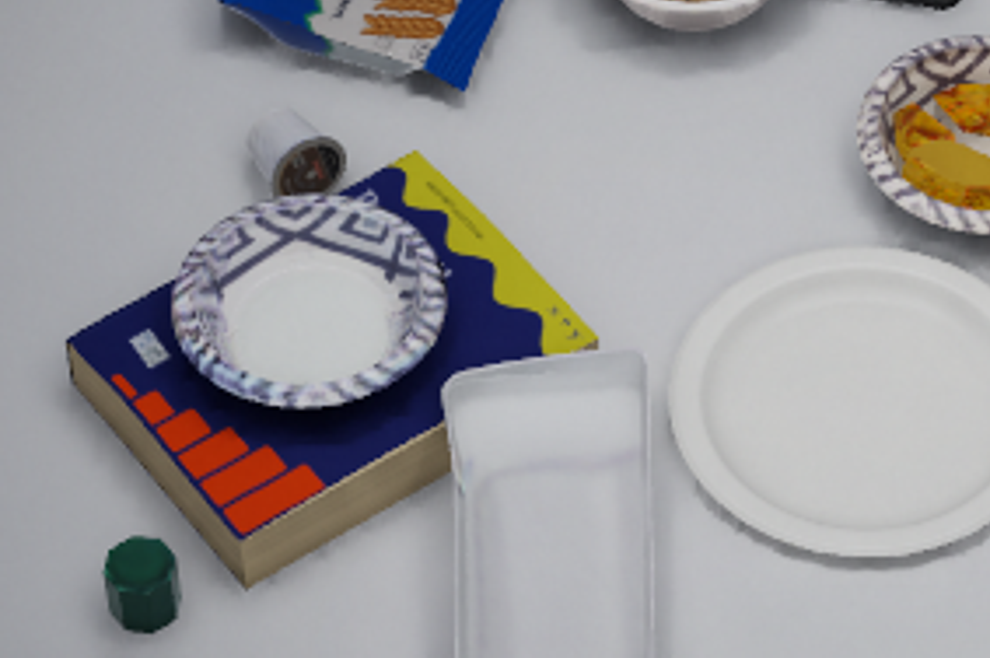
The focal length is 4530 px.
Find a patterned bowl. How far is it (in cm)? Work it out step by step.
Position in the image: (365, 316)
Opposite edges: (172, 299), (446, 299)
Span in pixels = 446 − 172 = 274 px
Actual span ≈ 15.3 cm
Distance = focal length × actual span / span in pixels = 4530 × 15.3 / 274 = 253.0 cm
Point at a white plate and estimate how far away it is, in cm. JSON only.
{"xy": [806, 365], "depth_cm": 262.7}
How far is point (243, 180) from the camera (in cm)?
269.9
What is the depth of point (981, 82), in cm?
275.6
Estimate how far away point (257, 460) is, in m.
2.510
